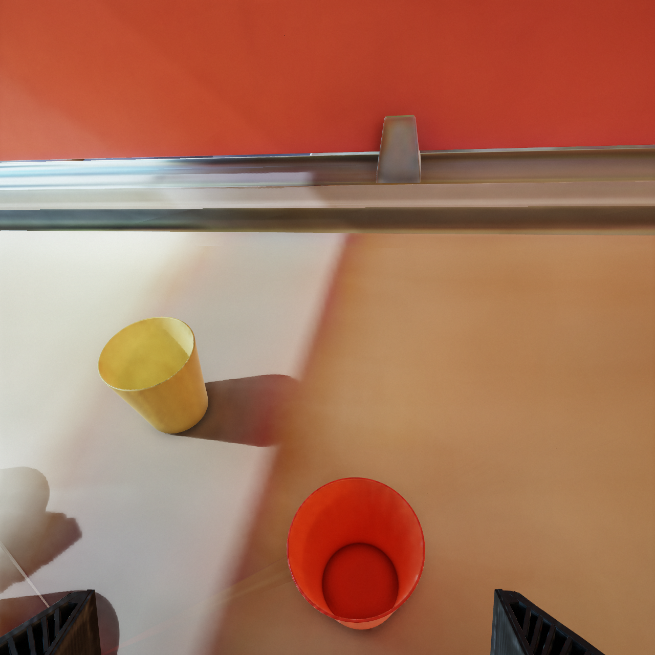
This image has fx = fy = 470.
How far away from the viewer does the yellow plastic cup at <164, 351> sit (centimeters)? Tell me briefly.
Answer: 41.5 centimeters.
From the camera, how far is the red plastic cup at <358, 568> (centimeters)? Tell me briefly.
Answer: Depth: 32.2 centimeters.
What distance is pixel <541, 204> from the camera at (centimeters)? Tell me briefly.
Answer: Estimated at 54.6 centimeters.
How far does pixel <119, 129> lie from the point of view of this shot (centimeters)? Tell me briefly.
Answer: Roughly 58.0 centimeters from the viewpoint.
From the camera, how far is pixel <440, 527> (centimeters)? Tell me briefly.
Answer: Around 33.8 centimeters.
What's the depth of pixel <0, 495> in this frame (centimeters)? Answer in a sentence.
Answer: I'd say 38.4 centimeters.
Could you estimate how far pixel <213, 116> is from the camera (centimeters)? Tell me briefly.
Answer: About 55.2 centimeters from the camera.
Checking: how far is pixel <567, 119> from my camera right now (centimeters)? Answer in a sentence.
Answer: I'd estimate 50.6 centimeters.
